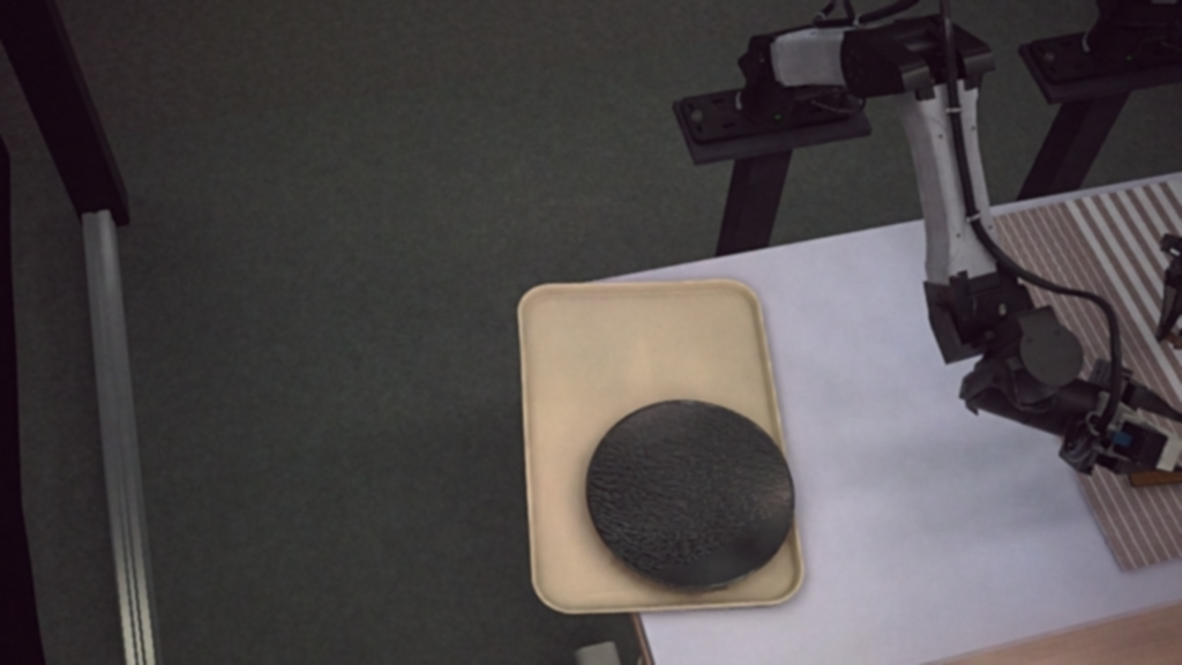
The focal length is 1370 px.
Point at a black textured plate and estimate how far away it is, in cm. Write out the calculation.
Location: (719, 485)
Edge pixels: (596, 447), (784, 541)
Size in the image = √((784 - 596)² + (541 - 447)²) = 210 px
True size ≈ 20.7 cm
Distance from the camera = focal length · true size / size in the image = 1370 · 20.7 / 210 = 135.0 cm
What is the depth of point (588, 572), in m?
1.331
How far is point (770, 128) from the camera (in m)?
1.622
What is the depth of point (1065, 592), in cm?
134.4
